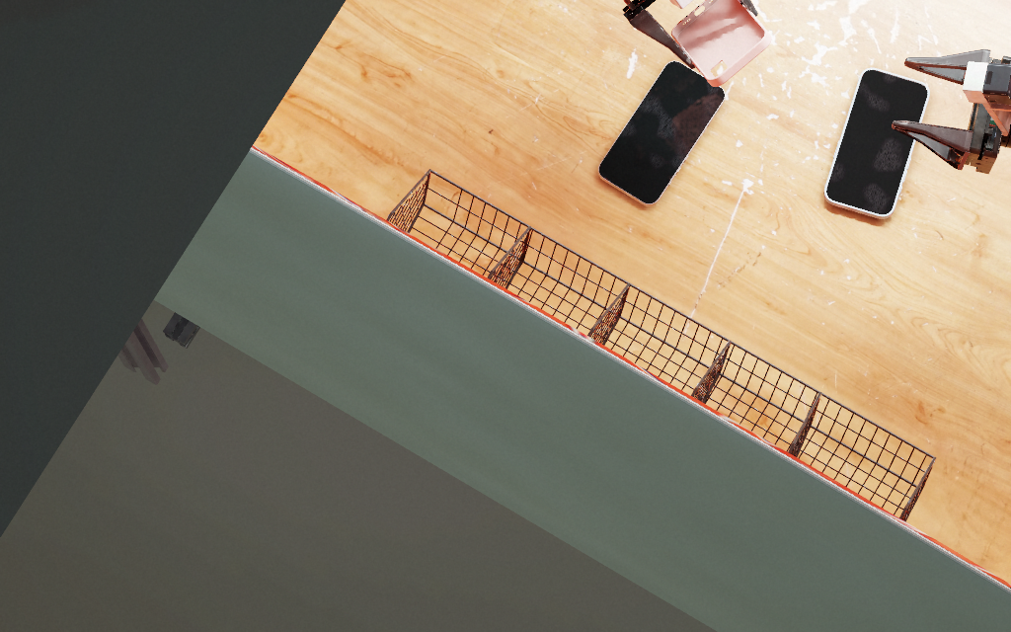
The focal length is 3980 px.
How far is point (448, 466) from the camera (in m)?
4.065
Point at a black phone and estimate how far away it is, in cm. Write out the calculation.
Position in the image: (878, 159)
Edge pixels: (856, 207), (897, 77)
Size in pixels = sqrt((897 - 856)^2 + (207 - 77)^2) = 136 px
Real size ≈ 14.5 cm
Depth = focal length * real size / size in pixels = 3980 * 14.5 / 136 = 424.3 cm
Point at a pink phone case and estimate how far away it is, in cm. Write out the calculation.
Position in the image: (744, 40)
Edge pixels: (691, 61), (750, 11)
Size in pixels = sqrt((750 - 691)^2 + (61 - 11)^2) = 77 px
Real size ≈ 7.7 cm
Depth = focal length * real size / size in pixels = 3980 * 7.7 / 77 = 398.0 cm
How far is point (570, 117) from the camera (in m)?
4.116
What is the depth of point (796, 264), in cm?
407.0
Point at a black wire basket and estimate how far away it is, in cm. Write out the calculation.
Position in the image: (706, 380)
Edge pixels: (408, 192), (921, 490)
Size in pixels = sqrt((921 - 408)^2 + (490 - 192)^2) = 593 px
Real size ≈ 56.6 cm
Depth = focal length * real size / size in pixels = 3980 * 56.6 / 593 = 379.9 cm
